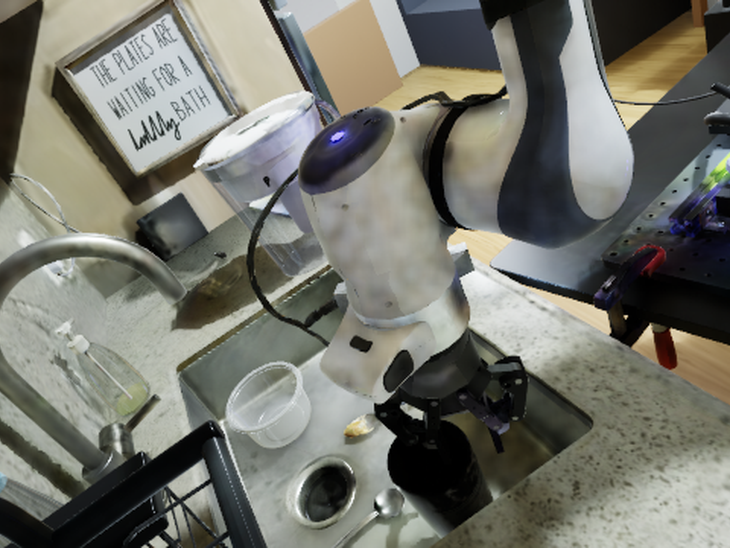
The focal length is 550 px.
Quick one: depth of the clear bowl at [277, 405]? The camera depth at the clear bowl at [277, 405] is 96.2 centimetres.
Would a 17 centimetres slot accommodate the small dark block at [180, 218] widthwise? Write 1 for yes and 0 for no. 1
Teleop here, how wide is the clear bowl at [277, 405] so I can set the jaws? Measured across, the clear bowl at [277, 405] comes to 13.9 centimetres.
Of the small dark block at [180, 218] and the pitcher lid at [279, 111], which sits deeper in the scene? Comparing how far the small dark block at [180, 218] and the pitcher lid at [279, 111] are from the camera, the farther is the small dark block.
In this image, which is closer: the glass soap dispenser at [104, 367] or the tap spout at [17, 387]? Of the glass soap dispenser at [104, 367] and the tap spout at [17, 387], the shallower in depth is the tap spout.
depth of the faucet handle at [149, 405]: In camera coordinates, the faucet handle at [149, 405] has a depth of 73.6 centimetres.
